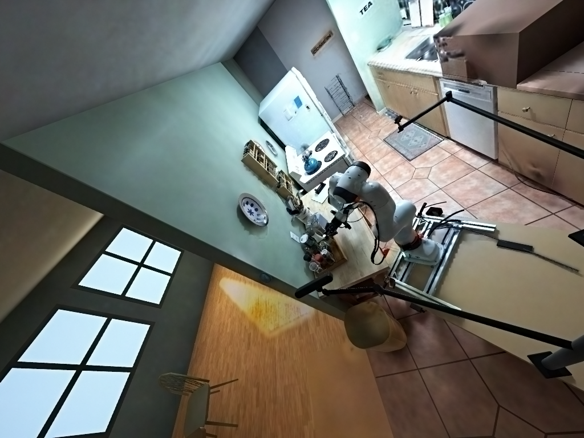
Distance, point 90,197 to point 273,307? Give it in centimeters.
264.5
i need the depth for point 108,55
Give it in centimeters.
61.6
As seen in the photo, which lies farther from the camera: point 556,211 or point 90,197?
point 556,211
What's the z-distance of point 188,89 from the camera? Give it in centimeters.
149.2
How far does point 23,9 lie from the point of view of this shot? Give it in centimeters.
34.2
How far would I have to move to get from point 81,98 to point 23,9 in a straight line? Give it in centimeters.
39.9
What distance separates point 81,98 from the camera? Give it in centimeters.
65.4
Does point 273,307 lie beyond 600 centimeters of the camera? Answer yes or no.
No.
